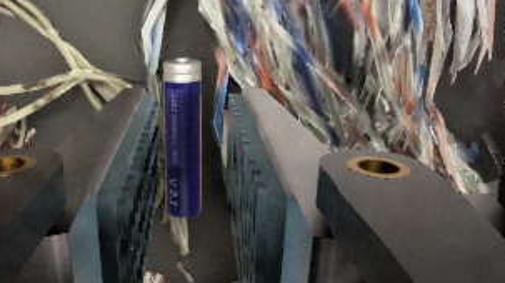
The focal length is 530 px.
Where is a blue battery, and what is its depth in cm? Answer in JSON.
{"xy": [180, 139], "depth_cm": 14.1}
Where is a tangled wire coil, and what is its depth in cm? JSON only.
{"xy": [352, 12], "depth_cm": 10.3}
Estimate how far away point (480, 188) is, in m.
0.135
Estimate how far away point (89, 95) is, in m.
0.143
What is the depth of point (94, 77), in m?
0.140
